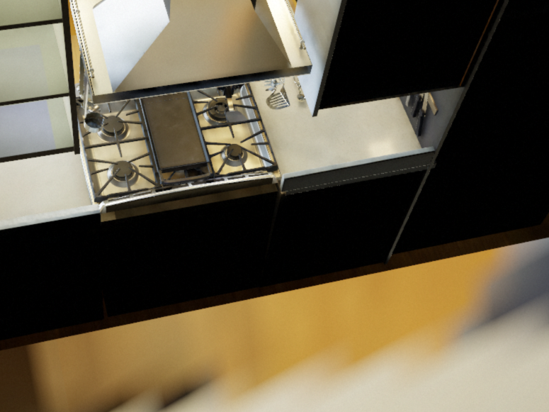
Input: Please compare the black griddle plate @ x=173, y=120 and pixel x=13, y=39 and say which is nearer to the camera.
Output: pixel x=13, y=39
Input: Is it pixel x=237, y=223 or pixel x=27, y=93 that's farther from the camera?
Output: pixel x=237, y=223
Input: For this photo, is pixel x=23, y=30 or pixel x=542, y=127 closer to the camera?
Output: pixel x=23, y=30
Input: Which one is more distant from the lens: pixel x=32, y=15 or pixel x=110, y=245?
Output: pixel x=110, y=245
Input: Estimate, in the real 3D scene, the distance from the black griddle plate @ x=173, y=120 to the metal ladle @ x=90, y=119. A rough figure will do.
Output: 0.5 metres
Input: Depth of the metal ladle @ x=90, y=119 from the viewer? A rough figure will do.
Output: 3.5 metres
